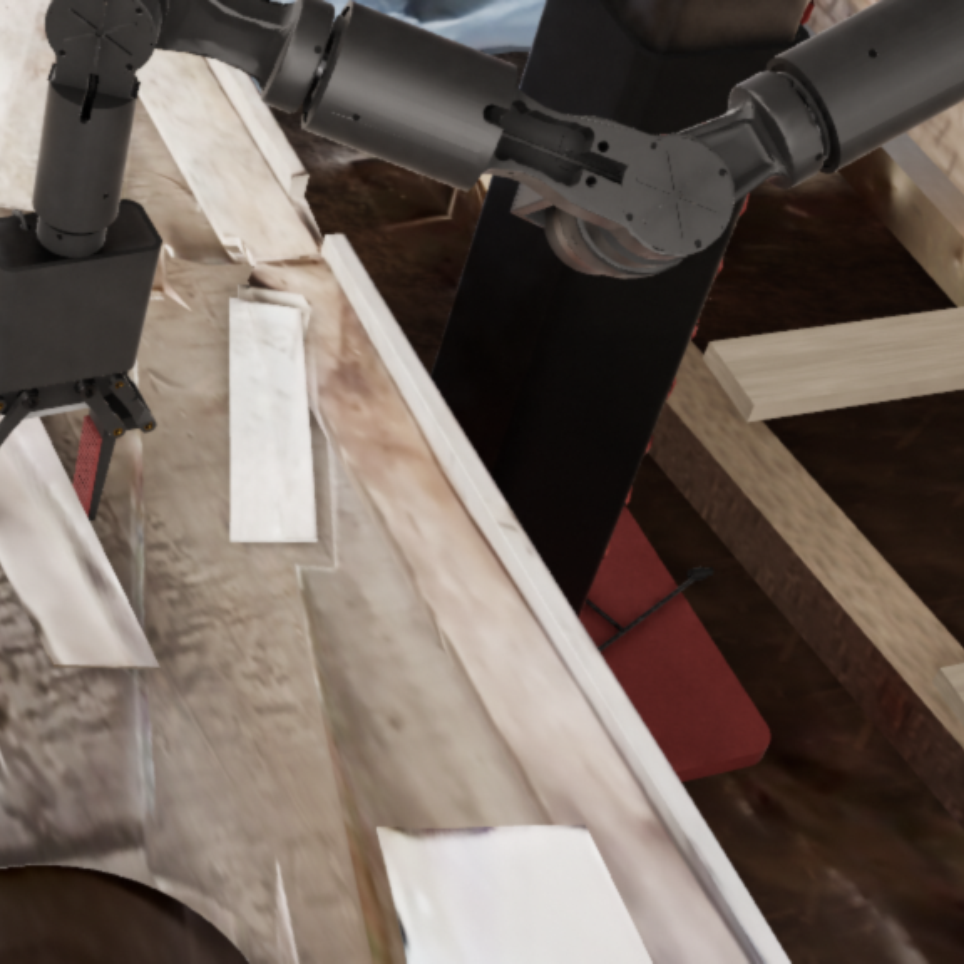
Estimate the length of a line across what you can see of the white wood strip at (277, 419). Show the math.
True size ~ 5.1 cm
Opposite edges: (231, 420), (309, 419)
Apparent size = sqrt((309 - 231)**2 + (420 - 419)**2) = 78 px
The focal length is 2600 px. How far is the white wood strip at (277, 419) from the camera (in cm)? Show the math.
Depth = focal length * true size / apparent size = 2600 * 5.1 / 78 = 170.0 cm
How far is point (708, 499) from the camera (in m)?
2.746
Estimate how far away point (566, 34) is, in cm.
207.2
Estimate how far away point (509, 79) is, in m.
1.349
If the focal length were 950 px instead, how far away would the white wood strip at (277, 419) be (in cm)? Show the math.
Depth = focal length * true size / apparent size = 950 * 5.1 / 78 = 62.1 cm
